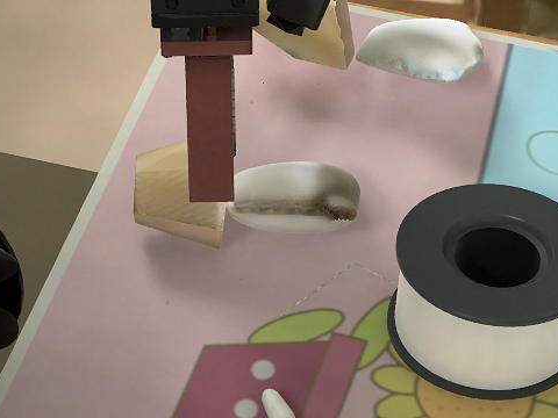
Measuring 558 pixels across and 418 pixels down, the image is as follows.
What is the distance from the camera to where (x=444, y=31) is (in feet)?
3.508

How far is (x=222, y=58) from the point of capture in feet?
3.057

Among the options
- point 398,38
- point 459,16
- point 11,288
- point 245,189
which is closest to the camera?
point 245,189

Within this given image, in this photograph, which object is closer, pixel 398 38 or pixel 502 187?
pixel 502 187

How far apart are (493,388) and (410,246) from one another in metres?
0.069

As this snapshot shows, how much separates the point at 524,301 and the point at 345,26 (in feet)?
0.719

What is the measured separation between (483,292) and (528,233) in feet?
0.152

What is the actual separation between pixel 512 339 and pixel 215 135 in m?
0.152

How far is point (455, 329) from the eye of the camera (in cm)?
91.8

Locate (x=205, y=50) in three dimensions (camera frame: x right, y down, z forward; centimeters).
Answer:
(-3.0, -6.5, 91.1)

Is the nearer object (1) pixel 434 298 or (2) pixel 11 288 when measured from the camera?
(1) pixel 434 298

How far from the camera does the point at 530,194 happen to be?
96.3cm

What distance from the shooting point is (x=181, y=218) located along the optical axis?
0.972m

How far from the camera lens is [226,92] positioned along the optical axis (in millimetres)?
937

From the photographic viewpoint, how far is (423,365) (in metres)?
0.942

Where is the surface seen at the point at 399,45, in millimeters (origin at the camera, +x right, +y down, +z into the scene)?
(57, -77, 1053)

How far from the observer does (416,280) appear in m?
0.919
